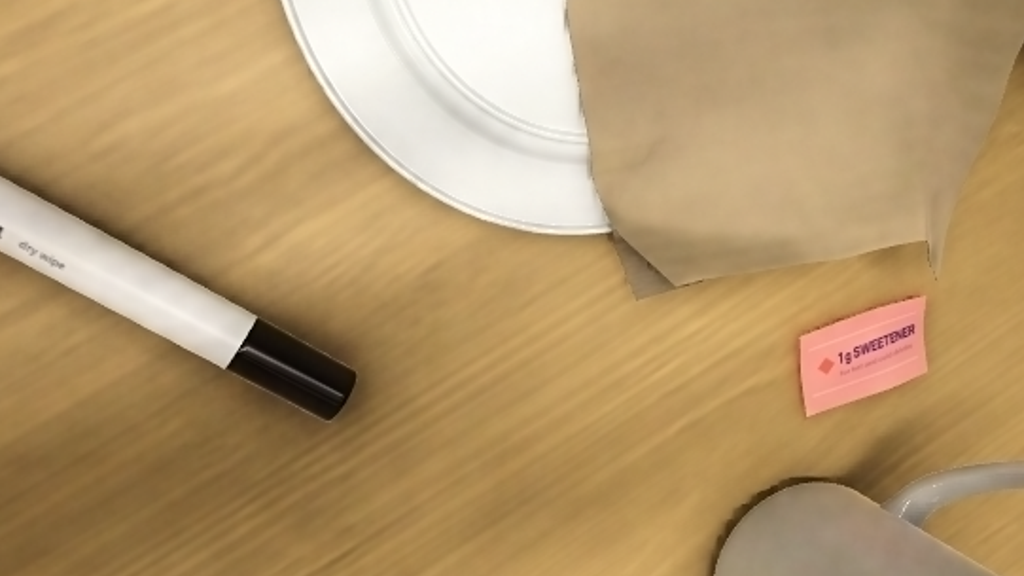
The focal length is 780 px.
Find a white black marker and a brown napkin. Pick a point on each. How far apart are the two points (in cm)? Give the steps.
White black marker: at (125, 275), depth ≈ 21.6 cm
Brown napkin: at (877, 93), depth ≈ 24.6 cm
Difference in the image plane ≈ 22.9 cm
Depth difference = 24.6 − 21.6 = 3.0 cm
Straight-line distance = √(difference in the image plane² + depth difference²) = √(22.9² + 3.0²) = 23.1 cm
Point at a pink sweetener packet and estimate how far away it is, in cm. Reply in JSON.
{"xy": [845, 370], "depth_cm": 30.3}
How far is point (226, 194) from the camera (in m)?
0.23
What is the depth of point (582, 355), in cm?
27.6
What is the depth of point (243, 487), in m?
0.26
